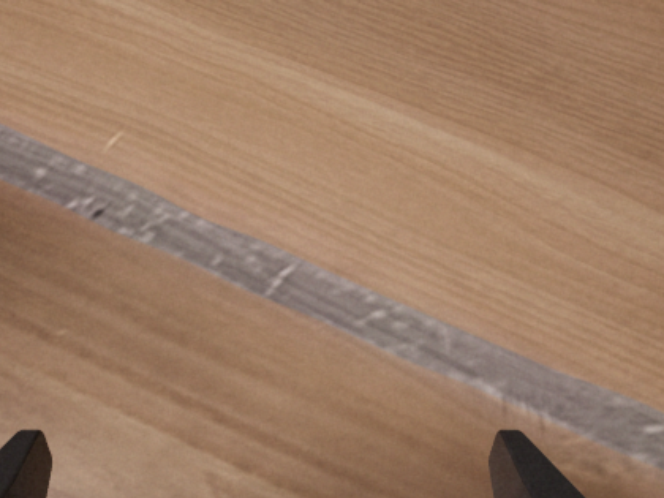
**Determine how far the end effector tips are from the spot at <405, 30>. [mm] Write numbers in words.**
Two hundred fifty-two millimetres

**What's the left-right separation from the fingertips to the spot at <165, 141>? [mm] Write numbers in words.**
Left: fifty millimetres

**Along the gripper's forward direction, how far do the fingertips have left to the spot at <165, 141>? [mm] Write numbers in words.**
One hundred ninety-one millimetres

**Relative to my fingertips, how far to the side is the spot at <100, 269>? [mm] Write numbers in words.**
Left: seventy-three millimetres

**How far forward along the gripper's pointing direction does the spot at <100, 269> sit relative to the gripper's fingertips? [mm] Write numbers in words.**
One hundred thirty-seven millimetres

